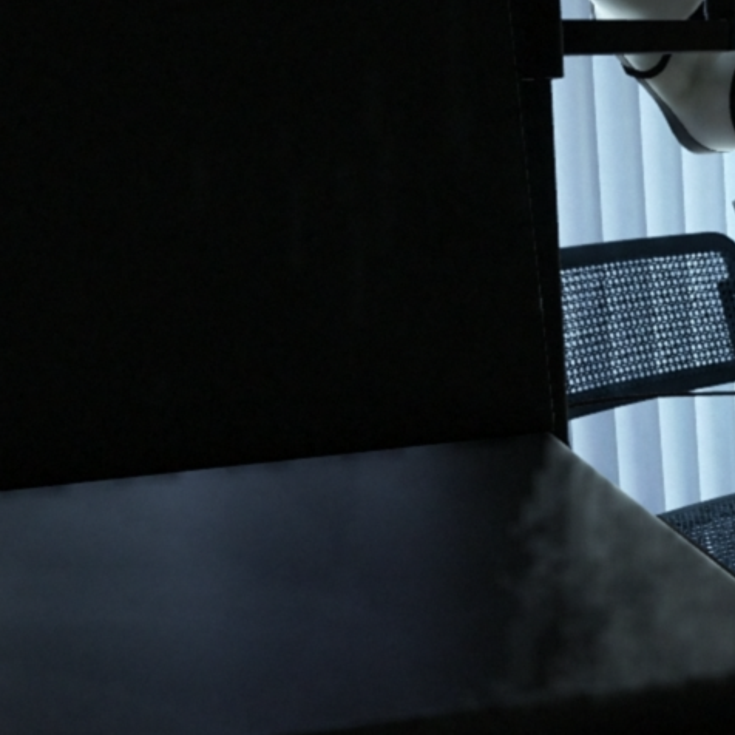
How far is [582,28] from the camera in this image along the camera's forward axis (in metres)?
0.708

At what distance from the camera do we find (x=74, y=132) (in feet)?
1.650

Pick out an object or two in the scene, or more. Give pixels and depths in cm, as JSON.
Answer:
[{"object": "chair", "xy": [724, 246], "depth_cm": 189.7}]

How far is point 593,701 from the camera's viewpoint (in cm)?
28.4

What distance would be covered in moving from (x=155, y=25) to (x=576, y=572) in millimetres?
302

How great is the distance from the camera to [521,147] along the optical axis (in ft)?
1.734

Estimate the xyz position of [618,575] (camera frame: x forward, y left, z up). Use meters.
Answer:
(0.359, -0.076, -0.063)

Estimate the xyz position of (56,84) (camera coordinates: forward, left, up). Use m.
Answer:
(0.502, 0.134, 0.122)

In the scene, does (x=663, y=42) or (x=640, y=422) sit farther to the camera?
(x=640, y=422)

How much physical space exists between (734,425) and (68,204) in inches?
78.49

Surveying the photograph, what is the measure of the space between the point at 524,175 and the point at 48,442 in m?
0.240

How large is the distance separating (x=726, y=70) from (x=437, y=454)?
2.399 ft

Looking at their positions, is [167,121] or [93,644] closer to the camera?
[93,644]

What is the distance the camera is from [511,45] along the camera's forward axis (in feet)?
1.737

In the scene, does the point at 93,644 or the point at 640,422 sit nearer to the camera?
the point at 93,644

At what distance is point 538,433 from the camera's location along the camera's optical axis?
528 mm

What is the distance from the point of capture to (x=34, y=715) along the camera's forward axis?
0.973ft

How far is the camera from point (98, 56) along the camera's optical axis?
1.657 ft
